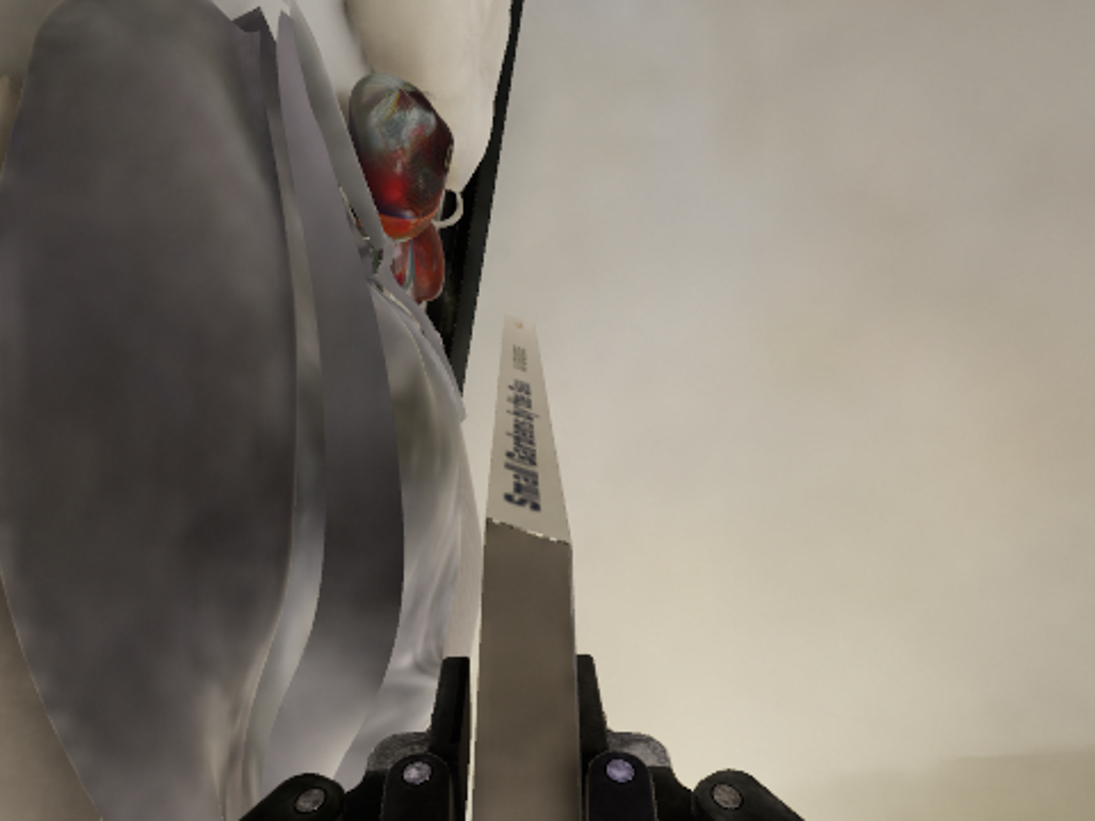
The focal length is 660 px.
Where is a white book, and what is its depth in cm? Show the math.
Pixel: (544, 778)
Opposite edges: (483, 566), (572, 566)
Size in pixels = 572 − 483 = 89 px
True size ≈ 1.6 cm
Distance = focal length × true size / size in pixels = 660 × 1.6 / 89 = 11.9 cm
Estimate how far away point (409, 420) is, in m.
0.28
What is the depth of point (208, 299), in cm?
14.9
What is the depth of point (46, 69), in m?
0.14
